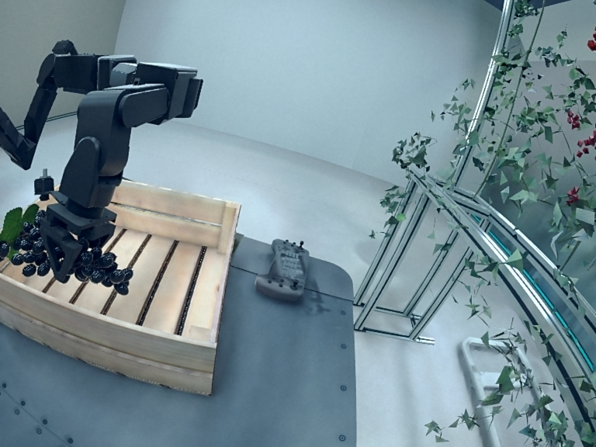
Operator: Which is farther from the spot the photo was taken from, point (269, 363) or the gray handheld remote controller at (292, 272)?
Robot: The gray handheld remote controller at (292, 272)
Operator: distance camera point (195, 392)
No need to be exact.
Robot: 0.34 metres
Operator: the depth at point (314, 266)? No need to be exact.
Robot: 0.72 metres
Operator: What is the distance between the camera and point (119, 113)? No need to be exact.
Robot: 0.26 metres
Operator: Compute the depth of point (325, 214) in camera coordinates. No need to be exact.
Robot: 2.19 metres
